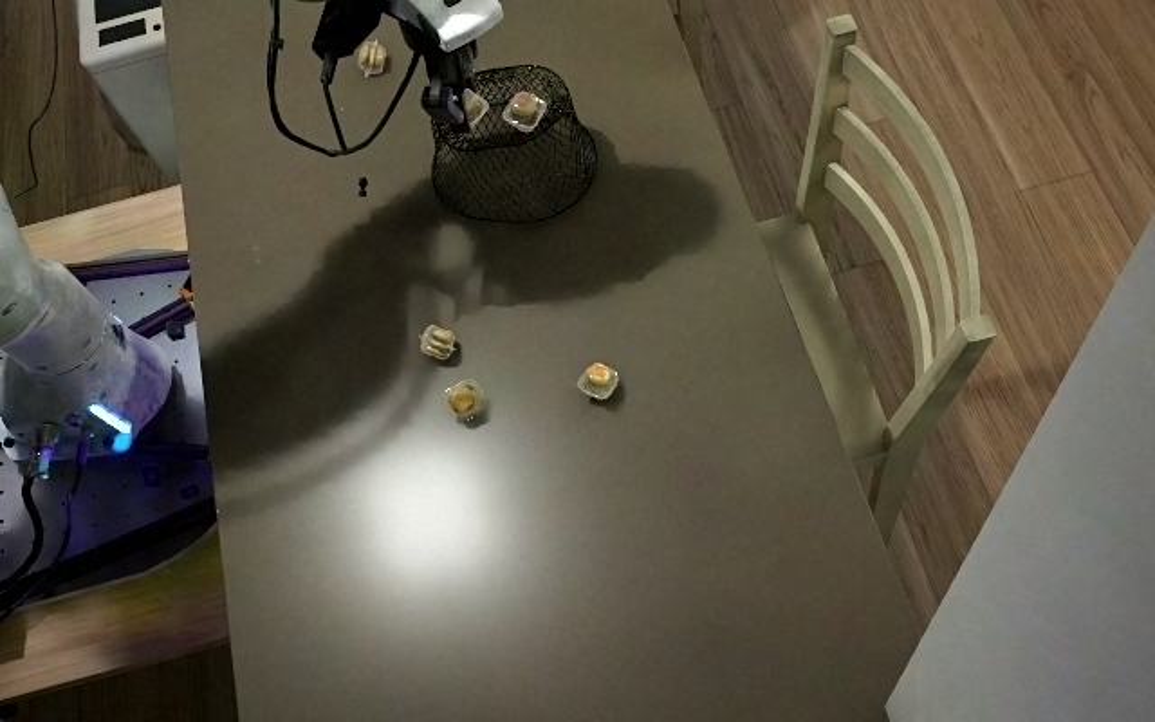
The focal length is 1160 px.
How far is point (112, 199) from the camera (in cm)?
261.8
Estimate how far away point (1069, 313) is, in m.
2.186
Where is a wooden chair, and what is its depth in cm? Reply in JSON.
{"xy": [874, 435], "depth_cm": 147.0}
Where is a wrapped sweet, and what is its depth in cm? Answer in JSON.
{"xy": [464, 394], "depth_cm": 120.0}
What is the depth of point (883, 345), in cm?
220.5
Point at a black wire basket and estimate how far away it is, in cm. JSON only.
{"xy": [502, 143], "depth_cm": 125.0}
